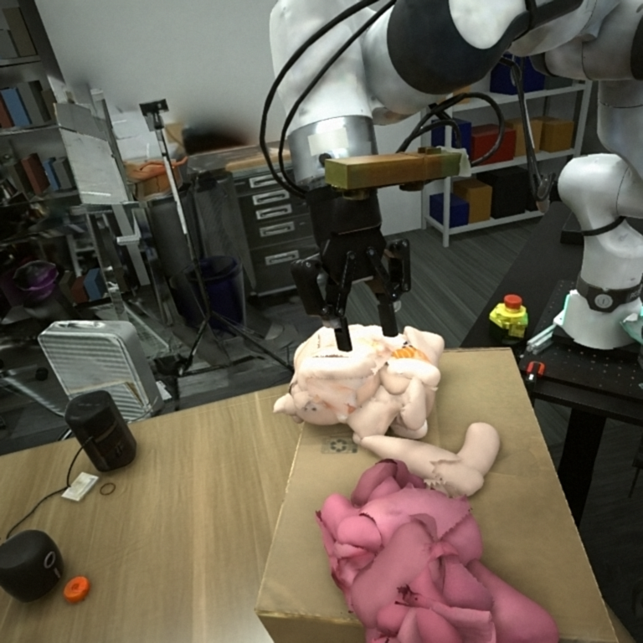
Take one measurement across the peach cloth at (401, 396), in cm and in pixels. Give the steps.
Physical size ~ 31.8 cm
Edge pixels: (299, 346), (499, 444)
Size in pixels = sqrt((499 - 299)**2 + (444 - 346)**2) = 223 px
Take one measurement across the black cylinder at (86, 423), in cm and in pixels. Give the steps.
Physical size ~ 17.6 cm
Edge pixels: (76, 396), (104, 472)
Size in pixels = sqrt((104 - 76)**2 + (472 - 396)**2) = 81 px
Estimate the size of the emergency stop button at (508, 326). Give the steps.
Physical size ~ 11.9 cm
Edge pixels: (508, 295), (508, 344)
Size in pixels = 344 - 295 = 49 px
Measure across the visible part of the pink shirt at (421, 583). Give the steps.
Physical size ~ 13.5 cm
Edge pixels: (363, 625), (482, 541)
Size in pixels = sqrt((482 - 363)**2 + (625 - 541)**2) = 146 px
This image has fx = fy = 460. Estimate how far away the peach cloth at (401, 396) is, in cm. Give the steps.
Distance from the camera = focal length * physical size / size in pixels = 460 * 31.8 / 223 = 65.6 cm
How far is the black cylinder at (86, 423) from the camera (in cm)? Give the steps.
Distance from the camera = focal length * physical size / size in pixels = 460 * 17.6 / 81 = 100.0 cm
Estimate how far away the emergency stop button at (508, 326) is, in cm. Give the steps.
Distance from the camera = focal length * physical size / size in pixels = 460 * 11.9 / 49 = 111.7 cm
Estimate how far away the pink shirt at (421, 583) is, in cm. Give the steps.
Distance from the camera = focal length * physical size / size in pixels = 460 * 13.5 / 146 = 42.5 cm
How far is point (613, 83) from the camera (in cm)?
72.2
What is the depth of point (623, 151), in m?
0.79
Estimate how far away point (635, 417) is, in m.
0.90
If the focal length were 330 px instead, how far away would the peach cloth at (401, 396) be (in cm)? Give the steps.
Distance from the camera = focal length * physical size / size in pixels = 330 * 31.8 / 223 = 47.1 cm
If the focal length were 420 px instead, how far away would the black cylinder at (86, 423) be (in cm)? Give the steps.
Distance from the camera = focal length * physical size / size in pixels = 420 * 17.6 / 81 = 91.3 cm
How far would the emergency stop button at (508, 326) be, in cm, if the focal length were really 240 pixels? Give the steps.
Distance from the camera = focal length * physical size / size in pixels = 240 * 11.9 / 49 = 58.3 cm
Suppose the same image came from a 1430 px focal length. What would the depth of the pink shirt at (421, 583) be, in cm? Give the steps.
Distance from the camera = focal length * physical size / size in pixels = 1430 * 13.5 / 146 = 132.2 cm
